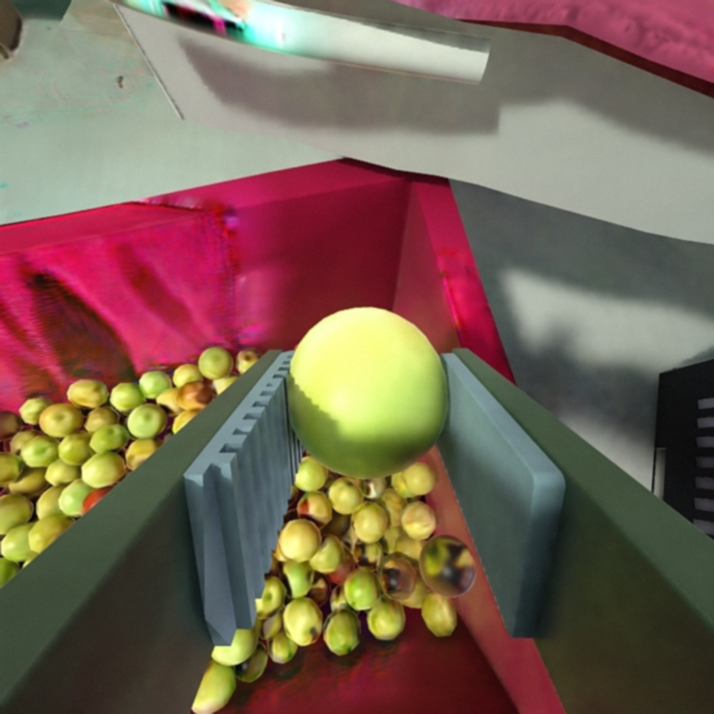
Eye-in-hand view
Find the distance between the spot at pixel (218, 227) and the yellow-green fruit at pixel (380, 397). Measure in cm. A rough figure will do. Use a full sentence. Going straight from the spot at pixel (218, 227) to the yellow-green fruit at pixel (380, 397) covers 18 centimetres.
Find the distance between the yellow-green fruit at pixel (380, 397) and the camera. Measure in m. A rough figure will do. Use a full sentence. The camera is separated from the yellow-green fruit at pixel (380, 397) by 0.06 metres.
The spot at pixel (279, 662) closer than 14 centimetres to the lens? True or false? False
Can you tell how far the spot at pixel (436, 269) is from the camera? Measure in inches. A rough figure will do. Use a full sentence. The spot at pixel (436, 269) sits 7 inches from the camera.
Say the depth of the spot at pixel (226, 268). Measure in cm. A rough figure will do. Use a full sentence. Measured from the camera, the spot at pixel (226, 268) is 23 centimetres away.
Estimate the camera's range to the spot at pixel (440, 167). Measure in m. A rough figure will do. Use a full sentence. From the viewpoint of this photo, the spot at pixel (440, 167) is 0.17 metres away.
